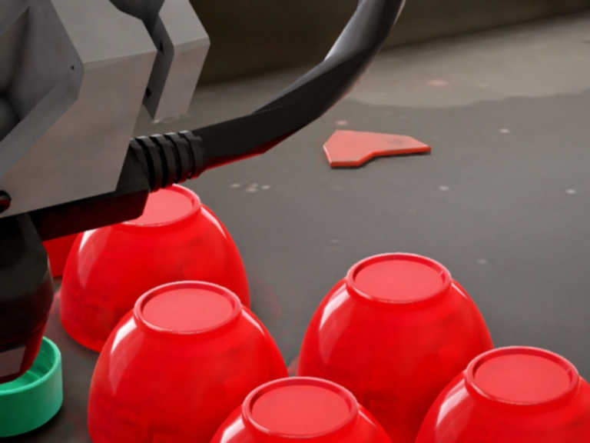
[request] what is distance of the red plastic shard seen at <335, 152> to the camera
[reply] Close to 0.548m.
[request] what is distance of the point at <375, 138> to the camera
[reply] Close to 0.556m.
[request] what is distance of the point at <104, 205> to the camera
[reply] Close to 0.306m.
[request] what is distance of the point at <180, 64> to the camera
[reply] Close to 0.279m.
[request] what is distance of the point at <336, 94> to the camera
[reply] Close to 0.329m.
